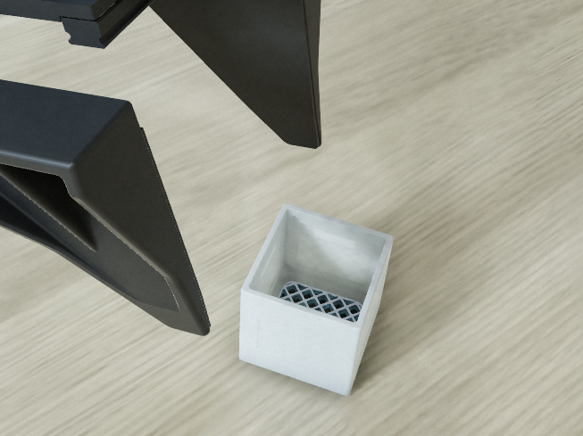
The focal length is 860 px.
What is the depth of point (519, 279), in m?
0.322
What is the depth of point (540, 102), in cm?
40.1
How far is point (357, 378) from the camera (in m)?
0.285
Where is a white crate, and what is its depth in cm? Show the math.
Location: (354, 274)
Edge pixels: (284, 374), (337, 218)
Span in the image = sqrt((337 - 284)^2 + (374 - 218)^2) = 165 px
Actual span ≈ 5.4 cm
Distance = focal length * actual span / span in the image = 860 * 5.4 / 165 = 28.1 cm
